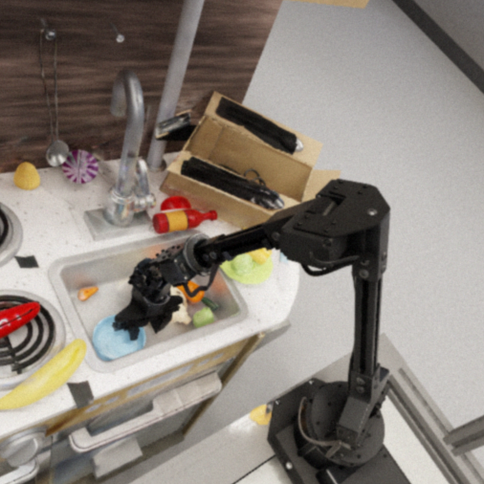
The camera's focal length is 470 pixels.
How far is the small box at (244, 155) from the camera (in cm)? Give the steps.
True size ~ 27.3 cm
Edge pixels: (165, 120), (308, 183)
Size in the image = sqrt((308 - 165)**2 + (183 - 120)**2) = 156 px
Depth = focal length * true size / size in the image = 470 * 27.3 / 156 = 82.2 cm
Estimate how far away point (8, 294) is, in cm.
62.0
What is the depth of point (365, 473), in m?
0.583
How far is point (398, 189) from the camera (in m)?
2.140
